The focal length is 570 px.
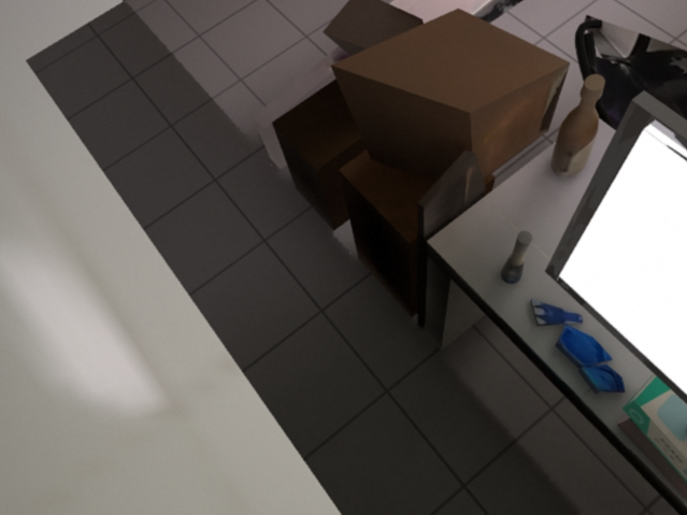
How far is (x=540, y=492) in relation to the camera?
1.850 meters

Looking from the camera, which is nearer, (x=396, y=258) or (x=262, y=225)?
(x=396, y=258)

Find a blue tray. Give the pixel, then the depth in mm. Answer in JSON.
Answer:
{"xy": [602, 375], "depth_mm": 1224}

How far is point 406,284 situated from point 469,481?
2.251 feet

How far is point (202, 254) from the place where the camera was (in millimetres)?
2371

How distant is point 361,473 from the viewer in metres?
1.939

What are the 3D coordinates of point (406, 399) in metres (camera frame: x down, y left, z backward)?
(0.506, -0.226, -2.025)

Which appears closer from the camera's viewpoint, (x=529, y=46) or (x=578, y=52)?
(x=529, y=46)

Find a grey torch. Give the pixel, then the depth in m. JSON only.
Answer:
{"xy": [512, 265], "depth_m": 1.289}

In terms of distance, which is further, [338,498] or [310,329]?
[310,329]

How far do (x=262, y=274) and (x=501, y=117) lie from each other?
4.160 feet

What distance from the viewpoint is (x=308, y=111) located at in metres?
2.048

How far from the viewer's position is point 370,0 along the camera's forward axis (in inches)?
70.90

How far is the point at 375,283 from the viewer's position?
2.225m

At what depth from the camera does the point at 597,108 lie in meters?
1.855

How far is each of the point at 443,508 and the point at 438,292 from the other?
75.5cm

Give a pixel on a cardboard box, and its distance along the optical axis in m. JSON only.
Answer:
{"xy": [435, 81], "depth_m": 1.280}

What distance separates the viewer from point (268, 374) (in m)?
2.123

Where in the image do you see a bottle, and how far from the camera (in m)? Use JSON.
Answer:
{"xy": [582, 122], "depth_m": 1.297}

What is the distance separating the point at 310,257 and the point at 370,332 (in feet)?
1.324

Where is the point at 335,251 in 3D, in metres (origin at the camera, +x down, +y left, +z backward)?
(-0.026, 0.031, -2.304)
